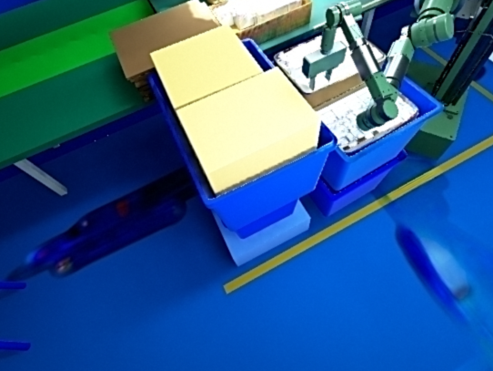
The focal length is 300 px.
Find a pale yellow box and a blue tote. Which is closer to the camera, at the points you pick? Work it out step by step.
Pale yellow box: pixel (192, 69), depth ≈ 95.4 cm
Blue tote: pixel (343, 170), depth ≈ 112.9 cm
Compare the depths: 95.4 < 112.9
Answer: pale yellow box
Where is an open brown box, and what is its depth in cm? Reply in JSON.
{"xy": [268, 31], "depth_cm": 127.7}
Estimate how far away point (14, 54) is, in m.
1.476
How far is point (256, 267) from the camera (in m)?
1.536
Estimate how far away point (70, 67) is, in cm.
137.3
